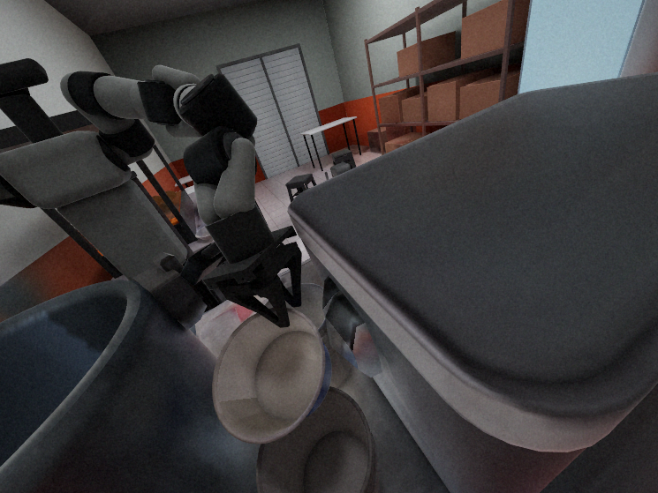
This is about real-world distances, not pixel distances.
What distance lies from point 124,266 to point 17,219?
0.991 metres

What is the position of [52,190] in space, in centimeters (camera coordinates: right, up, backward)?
(-64.2, 13.1, -55.3)

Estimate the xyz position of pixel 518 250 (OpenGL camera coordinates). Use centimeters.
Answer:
(9.8, -0.2, -11.6)

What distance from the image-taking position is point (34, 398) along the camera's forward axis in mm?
371

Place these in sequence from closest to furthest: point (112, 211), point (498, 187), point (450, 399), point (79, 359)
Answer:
1. point (450, 399)
2. point (498, 187)
3. point (79, 359)
4. point (112, 211)

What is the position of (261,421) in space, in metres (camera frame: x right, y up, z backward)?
(-0.075, -0.198, -0.264)

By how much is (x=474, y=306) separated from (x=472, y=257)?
32mm

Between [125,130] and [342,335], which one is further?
[125,130]

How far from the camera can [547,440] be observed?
0.279 ft

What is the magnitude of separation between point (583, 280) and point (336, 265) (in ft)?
0.446

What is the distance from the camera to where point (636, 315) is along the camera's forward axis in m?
0.081

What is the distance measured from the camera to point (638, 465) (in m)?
0.269

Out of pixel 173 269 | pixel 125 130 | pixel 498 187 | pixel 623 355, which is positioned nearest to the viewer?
pixel 623 355

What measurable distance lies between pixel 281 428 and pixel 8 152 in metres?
0.800

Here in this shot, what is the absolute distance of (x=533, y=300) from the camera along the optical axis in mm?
94

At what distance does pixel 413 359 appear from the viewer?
0.126m

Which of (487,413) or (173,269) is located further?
(173,269)

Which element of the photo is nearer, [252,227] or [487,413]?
[487,413]

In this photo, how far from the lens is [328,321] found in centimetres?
22.7

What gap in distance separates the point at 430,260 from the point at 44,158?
2.688 feet

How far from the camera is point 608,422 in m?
0.075

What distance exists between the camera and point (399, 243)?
0.152 metres

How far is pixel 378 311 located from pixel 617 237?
4.70 inches
